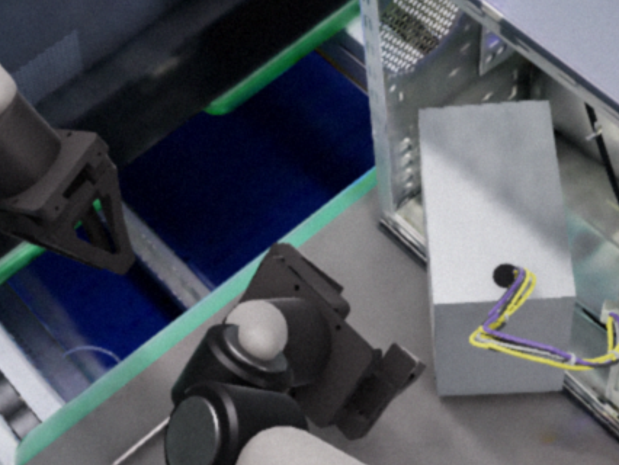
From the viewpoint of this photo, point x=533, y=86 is 1114 millimetres away.
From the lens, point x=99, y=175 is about 893 millimetres away.
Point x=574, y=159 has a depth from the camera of 1112 millimetres.
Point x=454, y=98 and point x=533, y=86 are 94 millimetres apart.
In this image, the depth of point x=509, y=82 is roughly 1094 millimetres.
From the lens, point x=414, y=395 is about 1033 millimetres away.
